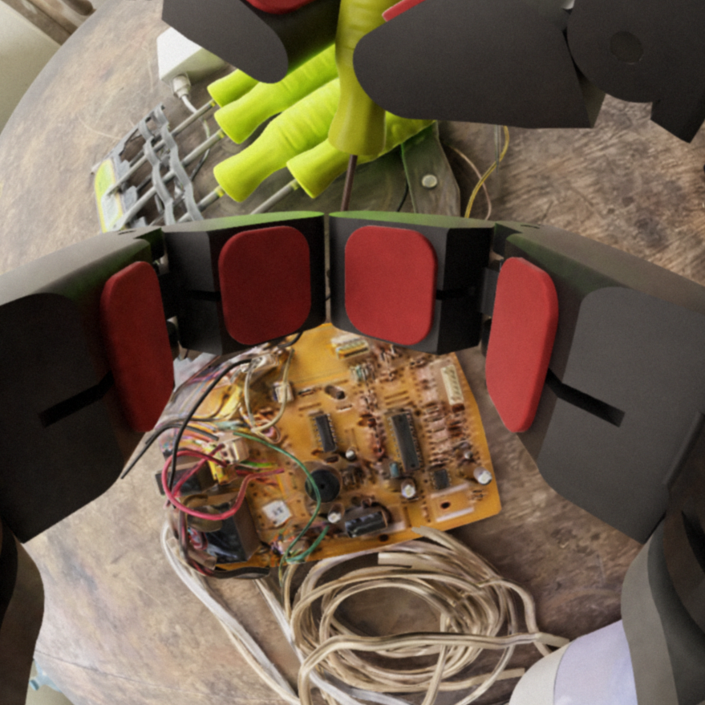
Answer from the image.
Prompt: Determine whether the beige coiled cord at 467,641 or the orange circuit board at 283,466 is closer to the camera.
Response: The beige coiled cord.

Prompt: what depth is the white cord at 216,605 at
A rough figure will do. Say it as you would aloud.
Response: Twenty-one centimetres.

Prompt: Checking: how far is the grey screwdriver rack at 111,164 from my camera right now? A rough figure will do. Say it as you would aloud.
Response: Twenty-three centimetres.

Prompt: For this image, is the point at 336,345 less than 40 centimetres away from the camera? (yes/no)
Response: Yes.

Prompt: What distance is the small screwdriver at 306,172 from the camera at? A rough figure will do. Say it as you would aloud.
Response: Sixteen centimetres.

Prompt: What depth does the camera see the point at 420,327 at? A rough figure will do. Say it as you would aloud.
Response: Eleven centimetres.

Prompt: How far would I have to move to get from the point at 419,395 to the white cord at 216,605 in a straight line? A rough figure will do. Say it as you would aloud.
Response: Nineteen centimetres.

